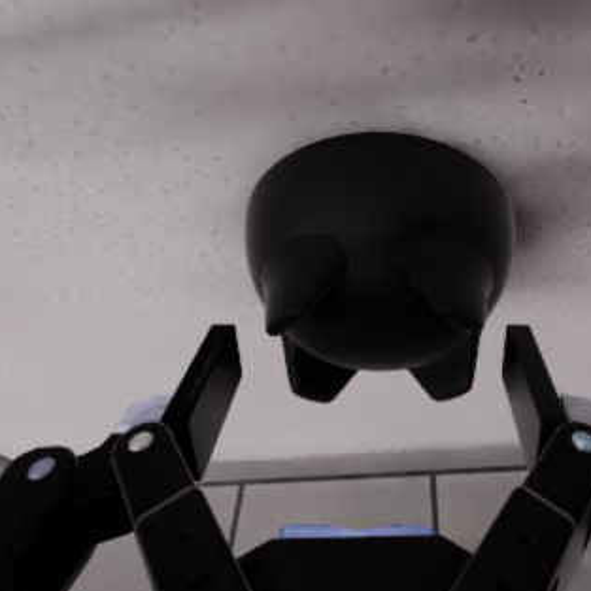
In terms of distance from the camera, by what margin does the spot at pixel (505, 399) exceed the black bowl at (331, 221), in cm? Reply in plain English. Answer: By about 19.9 cm.
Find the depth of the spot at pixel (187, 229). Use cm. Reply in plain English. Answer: About 23.6 cm.
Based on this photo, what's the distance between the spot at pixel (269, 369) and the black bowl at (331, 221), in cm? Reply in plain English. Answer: They're about 20.5 cm apart.
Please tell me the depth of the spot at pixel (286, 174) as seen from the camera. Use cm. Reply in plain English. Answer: About 17.9 cm.
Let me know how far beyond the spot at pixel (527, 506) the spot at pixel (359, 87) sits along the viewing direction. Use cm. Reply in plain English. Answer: Roughly 6.1 cm.
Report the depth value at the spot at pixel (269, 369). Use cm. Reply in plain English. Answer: Looks like 35.5 cm.
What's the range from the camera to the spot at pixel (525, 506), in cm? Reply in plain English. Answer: Roughly 9.3 cm.
